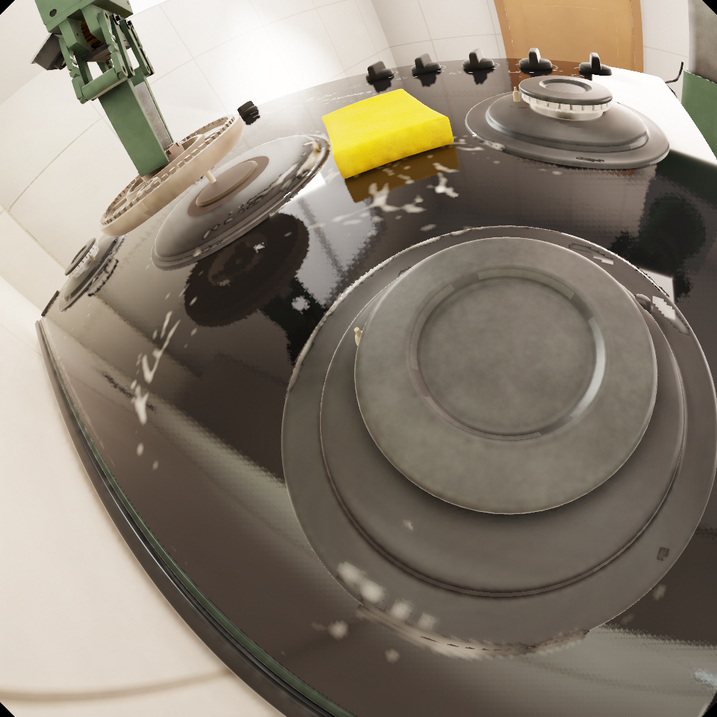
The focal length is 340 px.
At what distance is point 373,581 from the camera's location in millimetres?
83

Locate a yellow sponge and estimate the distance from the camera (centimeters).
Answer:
(395,132), 18.5 centimeters

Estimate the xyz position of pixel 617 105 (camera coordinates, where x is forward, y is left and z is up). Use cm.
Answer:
(15.6, -19.8, 19.4)

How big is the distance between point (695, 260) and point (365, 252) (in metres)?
0.159

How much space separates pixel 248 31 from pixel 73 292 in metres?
1.615

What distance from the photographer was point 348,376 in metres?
0.115

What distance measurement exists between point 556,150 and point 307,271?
0.165m

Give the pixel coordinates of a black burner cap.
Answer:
(484, 334)

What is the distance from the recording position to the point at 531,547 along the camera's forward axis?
0.069 m

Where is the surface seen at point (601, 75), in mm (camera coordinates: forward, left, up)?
(211, -263, 306)

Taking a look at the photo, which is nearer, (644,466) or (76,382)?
(644,466)

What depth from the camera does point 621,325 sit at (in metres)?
0.070

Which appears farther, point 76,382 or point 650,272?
point 76,382

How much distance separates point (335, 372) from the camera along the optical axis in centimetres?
11.9

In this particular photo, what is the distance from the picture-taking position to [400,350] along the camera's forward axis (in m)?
0.090

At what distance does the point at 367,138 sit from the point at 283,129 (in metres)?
0.225

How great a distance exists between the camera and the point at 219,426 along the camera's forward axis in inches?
5.33

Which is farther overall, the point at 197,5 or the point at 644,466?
the point at 197,5

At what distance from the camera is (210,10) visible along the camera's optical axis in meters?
0.833
